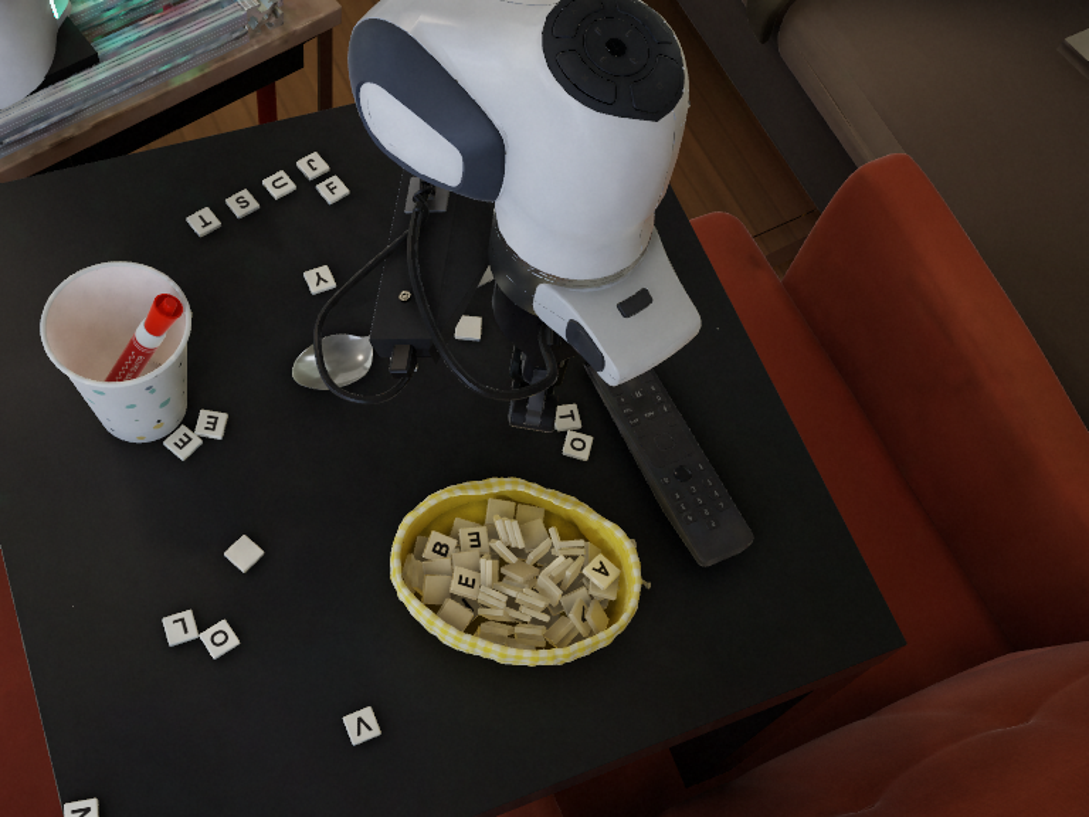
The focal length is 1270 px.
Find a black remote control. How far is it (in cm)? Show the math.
Position in the image: (665, 434)
Edge pixels: (641, 470), (694, 438)
Size in pixels = √((694 − 641)² + (470 − 438)²) = 62 px
True size ≈ 4.5 cm
Depth = focal length × true size / size in pixels = 1270 × 4.5 / 62 = 92.2 cm
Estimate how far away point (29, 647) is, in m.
0.796
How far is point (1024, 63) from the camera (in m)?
1.794
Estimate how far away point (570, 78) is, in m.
0.572
